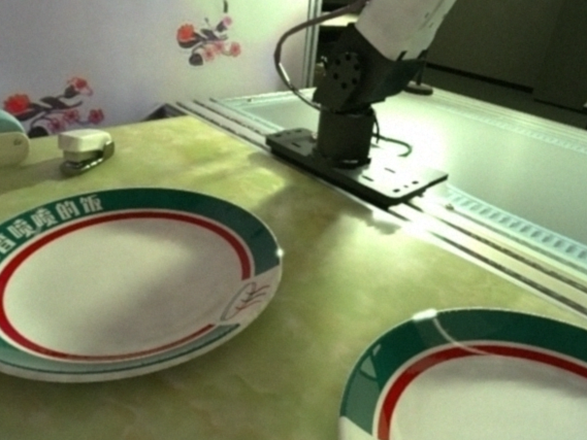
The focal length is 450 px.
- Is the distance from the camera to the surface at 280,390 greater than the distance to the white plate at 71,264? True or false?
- false
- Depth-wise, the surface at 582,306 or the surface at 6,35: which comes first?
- the surface at 582,306
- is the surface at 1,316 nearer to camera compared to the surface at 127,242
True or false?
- true
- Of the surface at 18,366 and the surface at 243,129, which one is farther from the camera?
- the surface at 243,129
